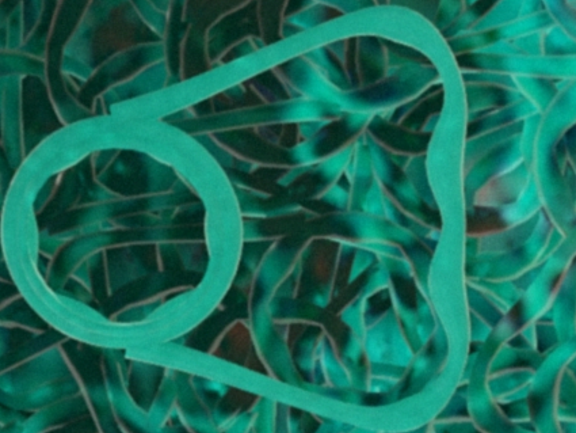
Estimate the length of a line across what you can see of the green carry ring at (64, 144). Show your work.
Physical size ≈ 6.2 cm
Edge pixels: (1, 226), (464, 217)
Size in pixels = √((464 - 1)² + (226 - 217)²) = 463 px
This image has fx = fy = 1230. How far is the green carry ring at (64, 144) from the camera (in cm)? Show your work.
Distance from the camera = focal length · physical size / size in pixels = 1230 · 6.2 / 463 = 16.5 cm
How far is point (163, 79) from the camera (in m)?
0.221
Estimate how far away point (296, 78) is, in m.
0.192
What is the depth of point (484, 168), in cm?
19.9
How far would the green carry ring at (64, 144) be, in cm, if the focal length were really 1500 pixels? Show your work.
Distance from the camera = focal length · physical size / size in pixels = 1500 · 6.2 / 463 = 20.1 cm
